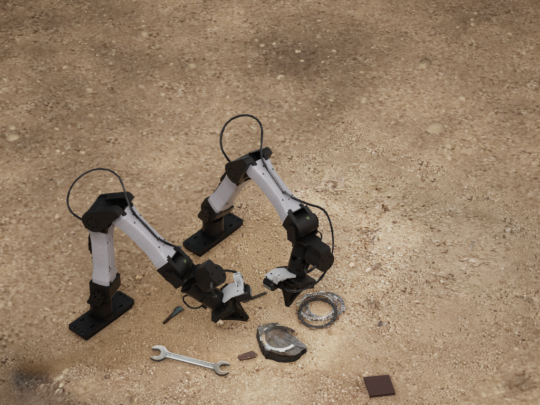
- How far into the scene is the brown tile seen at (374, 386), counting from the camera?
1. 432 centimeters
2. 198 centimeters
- 1. 432 centimeters
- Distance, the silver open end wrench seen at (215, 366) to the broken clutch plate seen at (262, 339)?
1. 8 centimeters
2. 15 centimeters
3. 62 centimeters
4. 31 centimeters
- 2. 15 centimeters
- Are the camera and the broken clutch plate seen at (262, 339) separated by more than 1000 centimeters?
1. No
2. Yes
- 1. No
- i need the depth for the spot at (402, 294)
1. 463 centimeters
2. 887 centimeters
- 1. 463 centimeters
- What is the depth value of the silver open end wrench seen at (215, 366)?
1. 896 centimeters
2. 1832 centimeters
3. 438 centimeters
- 3. 438 centimeters
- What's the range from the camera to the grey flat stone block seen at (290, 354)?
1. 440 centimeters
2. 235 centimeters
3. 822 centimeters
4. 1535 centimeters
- 1. 440 centimeters
